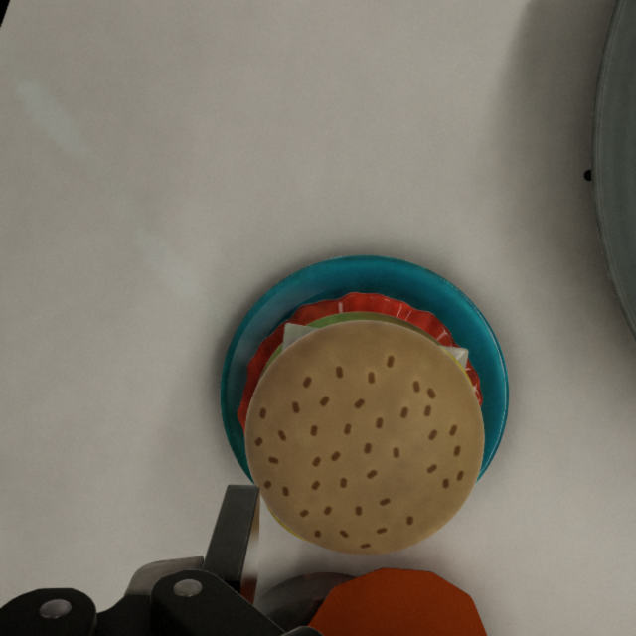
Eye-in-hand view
Q1. Report the depth value at point (x=372, y=483).
A1. Around 19.1 centimeters.

Q2. Report the depth value at the toy hamburger at (x=376, y=387).
A2. Around 18.8 centimeters.

Q3. Report the depth value at point (x=176, y=357).
A3. Around 25.9 centimeters.

Q4. Report the depth value at point (x=155, y=27).
A4. Around 24.0 centimeters.

